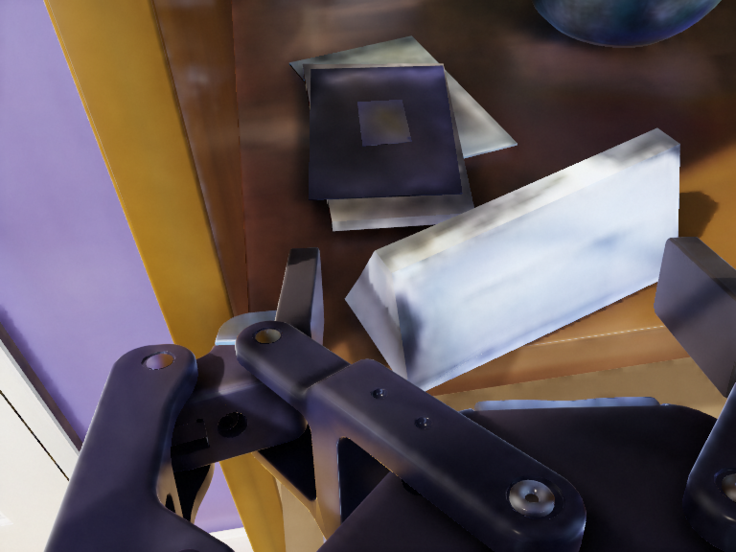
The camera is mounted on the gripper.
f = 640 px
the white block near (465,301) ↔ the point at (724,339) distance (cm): 5.8
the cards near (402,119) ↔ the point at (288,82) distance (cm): 6.2
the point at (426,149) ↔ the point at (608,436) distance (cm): 15.0
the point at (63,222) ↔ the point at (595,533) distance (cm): 63.4
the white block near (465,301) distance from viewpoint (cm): 16.3
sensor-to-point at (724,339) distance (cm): 13.4
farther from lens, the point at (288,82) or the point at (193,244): point at (288,82)
